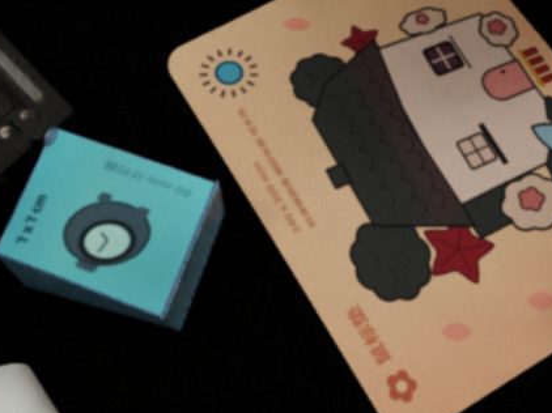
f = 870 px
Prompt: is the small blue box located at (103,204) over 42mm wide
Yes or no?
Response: yes

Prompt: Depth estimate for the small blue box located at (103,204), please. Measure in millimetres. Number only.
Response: 426

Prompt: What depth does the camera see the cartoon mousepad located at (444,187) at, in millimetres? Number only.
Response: 492

